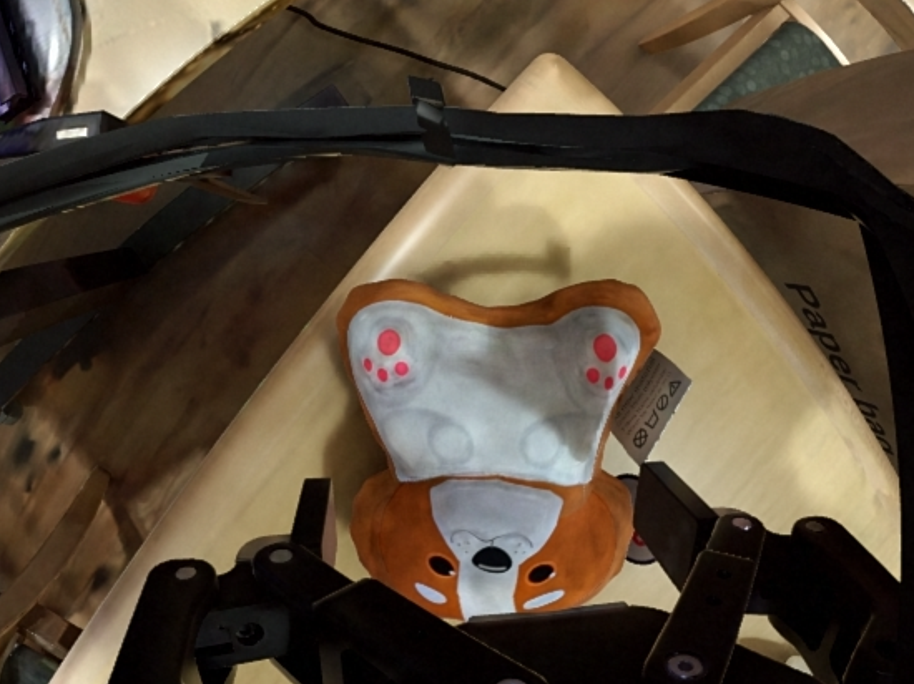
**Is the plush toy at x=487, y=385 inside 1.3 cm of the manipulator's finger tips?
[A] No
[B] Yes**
A

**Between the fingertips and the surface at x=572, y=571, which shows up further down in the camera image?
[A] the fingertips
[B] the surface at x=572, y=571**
B

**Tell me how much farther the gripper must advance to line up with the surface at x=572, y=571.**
0.9 cm.

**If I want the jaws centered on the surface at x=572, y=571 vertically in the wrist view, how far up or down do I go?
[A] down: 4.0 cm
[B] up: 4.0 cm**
A

